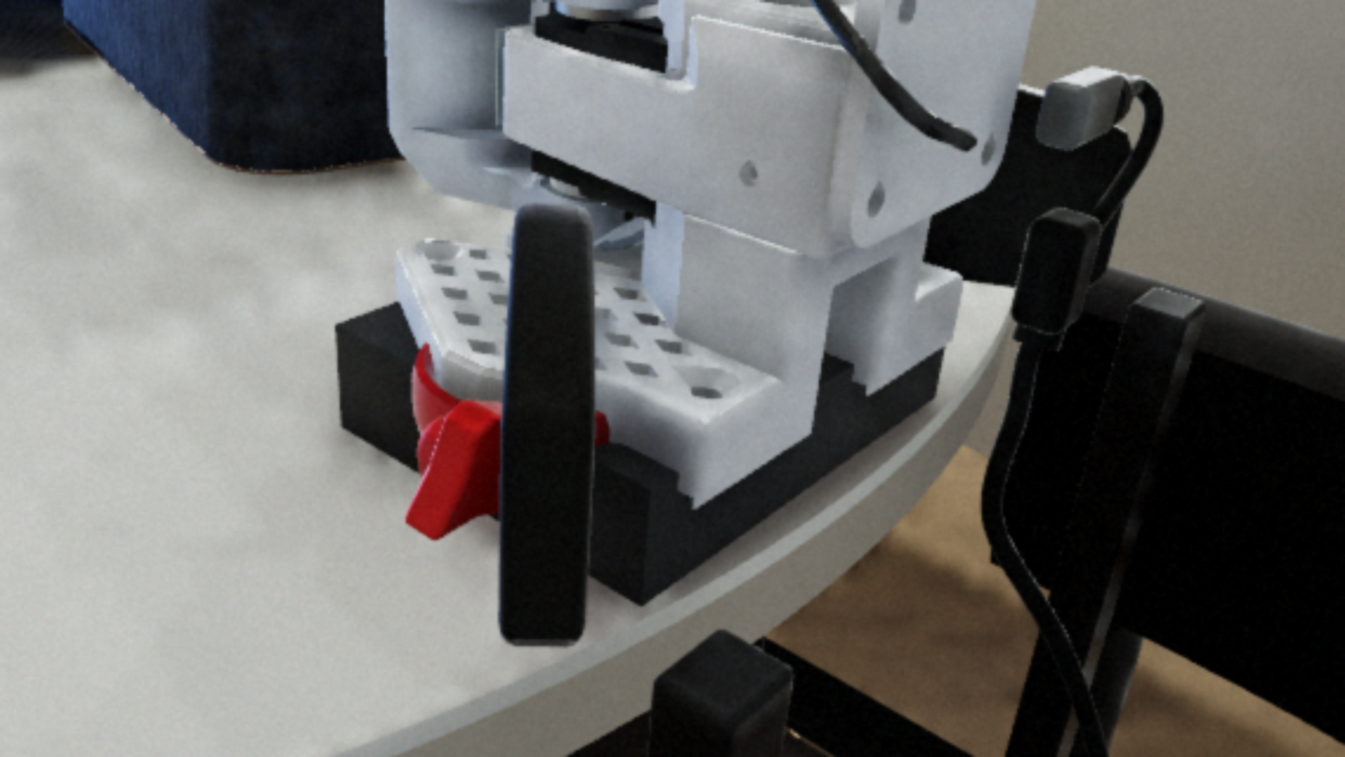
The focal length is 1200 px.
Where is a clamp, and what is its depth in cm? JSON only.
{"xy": [555, 336], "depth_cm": 14.5}
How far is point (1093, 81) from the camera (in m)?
0.195
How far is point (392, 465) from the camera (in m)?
0.228
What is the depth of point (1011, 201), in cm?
25.3
